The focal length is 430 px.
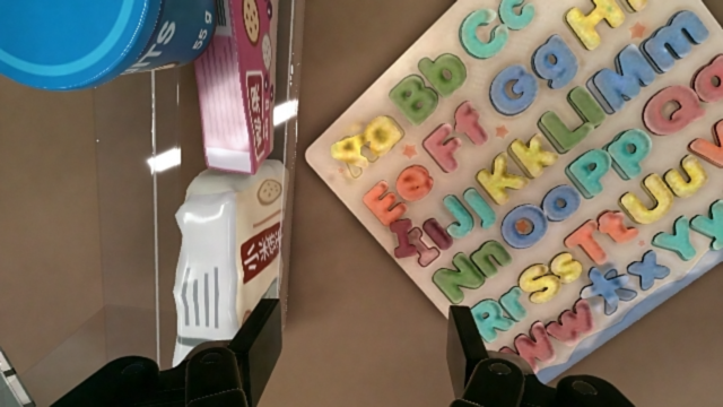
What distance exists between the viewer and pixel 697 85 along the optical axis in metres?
0.316

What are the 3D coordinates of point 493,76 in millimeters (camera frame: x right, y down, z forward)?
(100, -97, 326)

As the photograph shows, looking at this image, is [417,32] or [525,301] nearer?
[417,32]

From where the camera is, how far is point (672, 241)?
34.4cm

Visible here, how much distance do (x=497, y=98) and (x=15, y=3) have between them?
288 millimetres

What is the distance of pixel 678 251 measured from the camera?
0.348 meters

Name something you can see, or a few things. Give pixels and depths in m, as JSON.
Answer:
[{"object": "yellow puzzle letter", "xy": [351, 149], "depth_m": 0.343}, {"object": "pink snack package", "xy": [241, 31], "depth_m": 0.259}, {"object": "pinkish-red puzzle letter", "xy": [571, 325], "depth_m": 0.366}]

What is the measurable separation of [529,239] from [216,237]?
243 mm

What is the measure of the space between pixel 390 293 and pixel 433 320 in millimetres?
47

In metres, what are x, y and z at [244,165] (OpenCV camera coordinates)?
(-0.073, -0.024, 0.269)

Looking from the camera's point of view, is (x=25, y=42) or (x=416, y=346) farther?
(x=416, y=346)

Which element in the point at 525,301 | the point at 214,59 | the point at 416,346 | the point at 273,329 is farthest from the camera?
the point at 416,346

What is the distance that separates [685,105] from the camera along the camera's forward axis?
1.050ft

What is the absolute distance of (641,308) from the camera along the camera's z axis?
1.187 feet

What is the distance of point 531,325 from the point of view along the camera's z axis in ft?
1.216

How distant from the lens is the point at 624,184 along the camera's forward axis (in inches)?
13.34

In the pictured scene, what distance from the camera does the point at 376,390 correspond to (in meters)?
0.407

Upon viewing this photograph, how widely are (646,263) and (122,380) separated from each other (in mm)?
381
